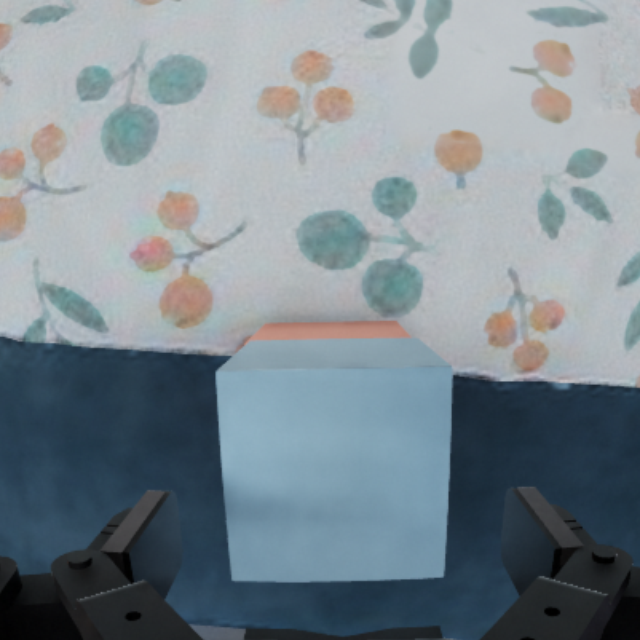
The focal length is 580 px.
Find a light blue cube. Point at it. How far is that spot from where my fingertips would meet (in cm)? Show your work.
Where the fingertips would meet: at (341, 516), depth: about 15.3 cm
Light blue cube: at (340, 489), depth: about 17.5 cm
Ahead = object depth - fingertip depth = 17.5 - 15.3 = 2.2 cm
Right of the fingertips: about 0.0 cm
Down from the fingertips: about -0.3 cm
Straight-line distance = sqrt(ahead^2 + right^2 + down^2) = sqrt(2.2^2 + 0.0^2 + (-0.3)^2) = 2.2 cm
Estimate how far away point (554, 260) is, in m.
0.301
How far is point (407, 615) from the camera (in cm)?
34.3
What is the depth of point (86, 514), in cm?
32.7
